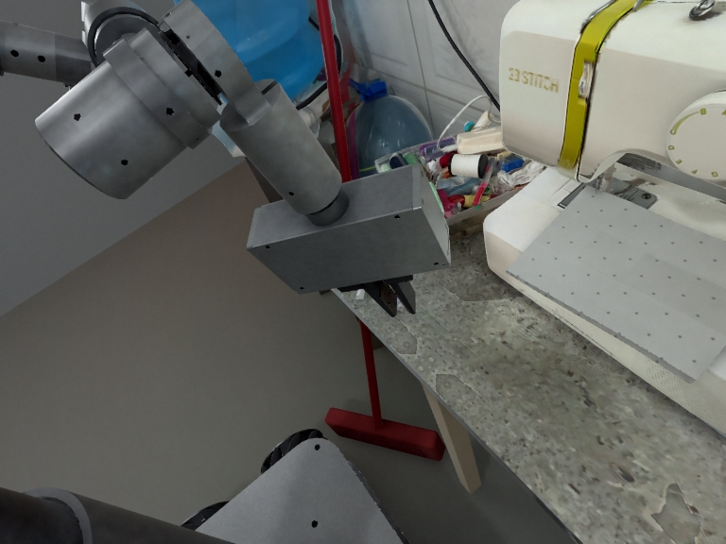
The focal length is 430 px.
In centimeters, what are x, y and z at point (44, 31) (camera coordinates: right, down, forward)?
(-33.7, -25.5, 45.7)

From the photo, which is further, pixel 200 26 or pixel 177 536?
pixel 177 536

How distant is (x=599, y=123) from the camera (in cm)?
27.9

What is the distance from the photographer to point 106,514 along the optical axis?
0.362 meters

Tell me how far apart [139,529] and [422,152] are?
1.791 ft

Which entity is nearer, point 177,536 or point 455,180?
point 177,536

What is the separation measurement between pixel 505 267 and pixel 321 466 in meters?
0.616

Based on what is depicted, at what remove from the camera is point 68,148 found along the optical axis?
0.664 feet

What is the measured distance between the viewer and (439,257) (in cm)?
34.6

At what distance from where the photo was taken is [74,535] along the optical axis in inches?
12.86

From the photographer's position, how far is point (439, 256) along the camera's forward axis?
0.345m

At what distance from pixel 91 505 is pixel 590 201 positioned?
0.517 meters

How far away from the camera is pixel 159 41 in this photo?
31.2 centimetres

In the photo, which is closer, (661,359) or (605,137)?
(605,137)

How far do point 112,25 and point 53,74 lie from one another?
0.241m

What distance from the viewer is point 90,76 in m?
0.208

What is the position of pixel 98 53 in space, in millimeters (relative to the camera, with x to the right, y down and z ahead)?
(-184, -152, 300)
